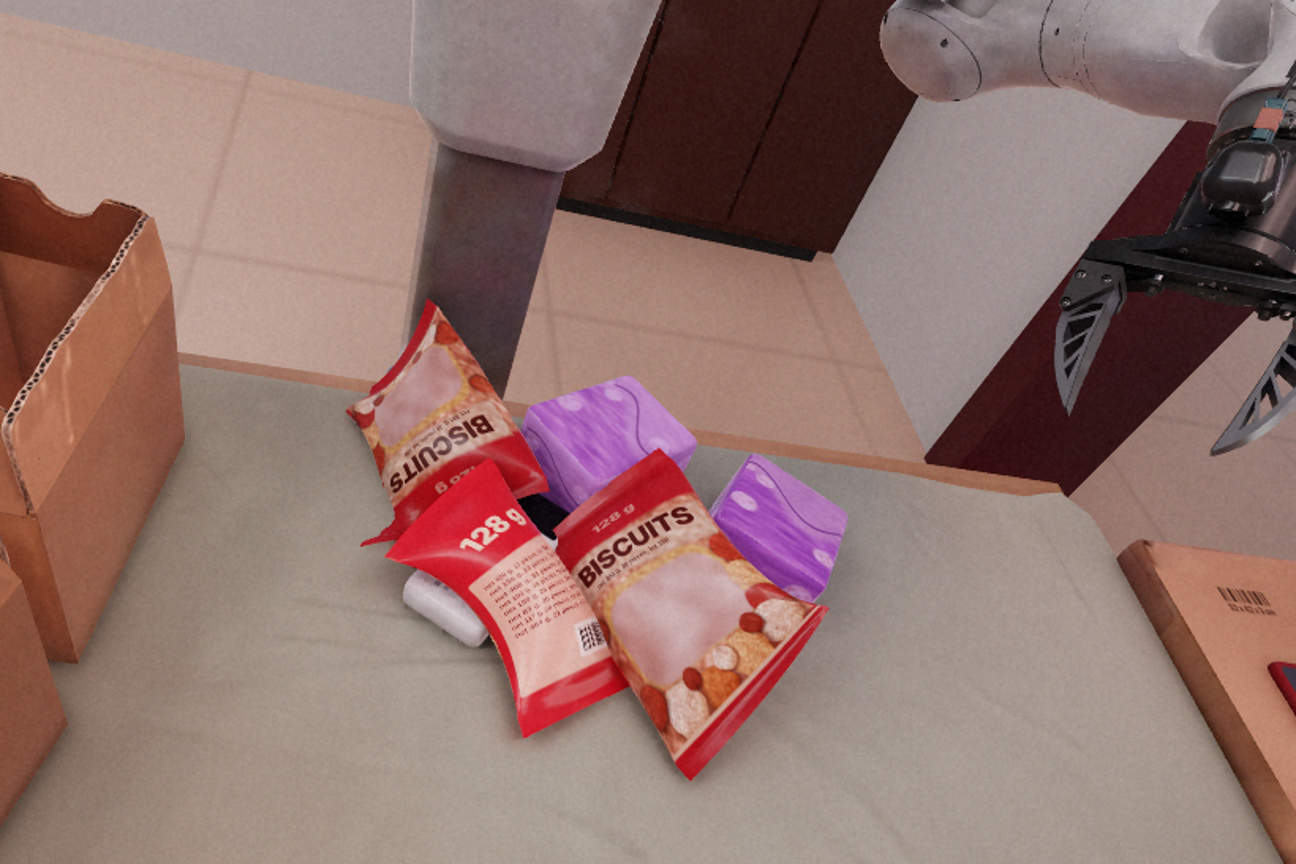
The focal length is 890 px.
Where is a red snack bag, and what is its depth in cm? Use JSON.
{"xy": [694, 673], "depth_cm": 60.5}
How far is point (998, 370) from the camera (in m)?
2.00
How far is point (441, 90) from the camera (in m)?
0.62
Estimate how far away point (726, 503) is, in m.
0.67
